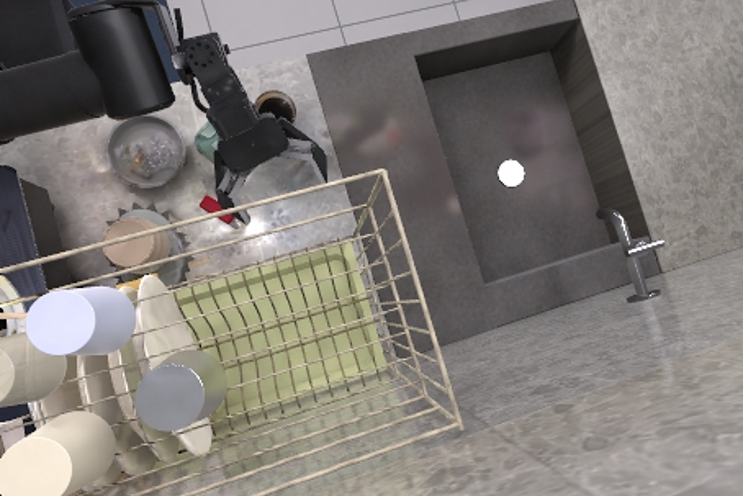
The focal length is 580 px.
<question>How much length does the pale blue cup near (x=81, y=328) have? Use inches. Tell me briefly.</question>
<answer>Looks like 3.9 in.</answer>
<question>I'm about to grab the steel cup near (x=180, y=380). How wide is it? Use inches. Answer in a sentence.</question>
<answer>That'd be about 2.4 in.</answer>
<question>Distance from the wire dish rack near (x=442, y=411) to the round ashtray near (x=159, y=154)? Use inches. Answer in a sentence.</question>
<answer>That's roughly 29.8 in.</answer>
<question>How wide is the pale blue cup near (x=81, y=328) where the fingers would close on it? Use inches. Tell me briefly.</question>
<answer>Looks like 2.2 in.</answer>
